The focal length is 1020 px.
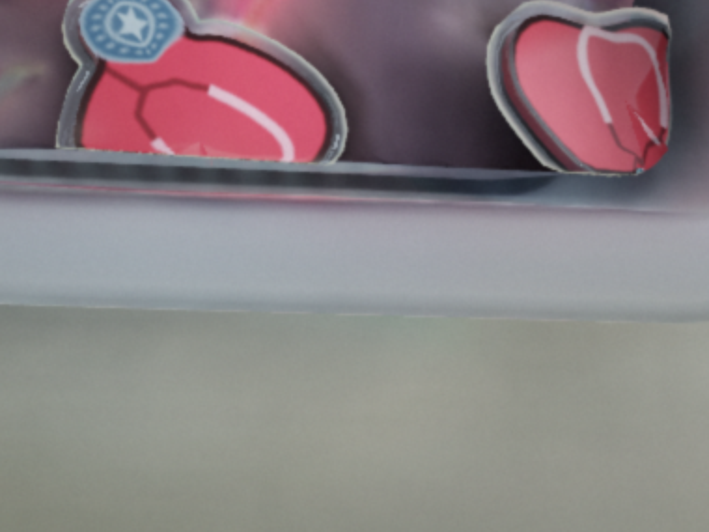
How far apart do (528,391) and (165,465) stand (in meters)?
0.085

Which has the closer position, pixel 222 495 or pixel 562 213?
pixel 562 213

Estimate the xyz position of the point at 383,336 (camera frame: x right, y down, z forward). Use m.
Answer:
(0.007, 0.017, 0.245)

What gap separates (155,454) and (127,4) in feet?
0.345

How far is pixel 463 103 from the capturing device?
0.204 metres

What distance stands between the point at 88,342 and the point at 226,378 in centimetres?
3.4

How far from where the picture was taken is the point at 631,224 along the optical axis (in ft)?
0.536

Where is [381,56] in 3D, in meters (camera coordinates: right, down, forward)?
(0.005, -0.041, 0.199)

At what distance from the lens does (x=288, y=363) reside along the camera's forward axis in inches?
9.57

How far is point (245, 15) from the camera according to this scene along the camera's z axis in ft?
0.660

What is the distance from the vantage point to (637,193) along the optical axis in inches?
7.98

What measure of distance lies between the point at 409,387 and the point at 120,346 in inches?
2.72

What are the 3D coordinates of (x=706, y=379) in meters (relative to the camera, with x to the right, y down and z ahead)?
(0.082, 0.026, 0.241)

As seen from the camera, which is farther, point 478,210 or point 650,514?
point 650,514

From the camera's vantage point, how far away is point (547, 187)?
245mm

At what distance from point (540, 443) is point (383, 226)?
95 millimetres

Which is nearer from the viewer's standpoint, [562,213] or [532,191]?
[562,213]

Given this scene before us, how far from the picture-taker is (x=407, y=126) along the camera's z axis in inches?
7.81

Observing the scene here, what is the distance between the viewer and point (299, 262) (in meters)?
0.161

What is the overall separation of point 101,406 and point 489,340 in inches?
3.63

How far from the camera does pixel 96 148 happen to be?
0.177 m
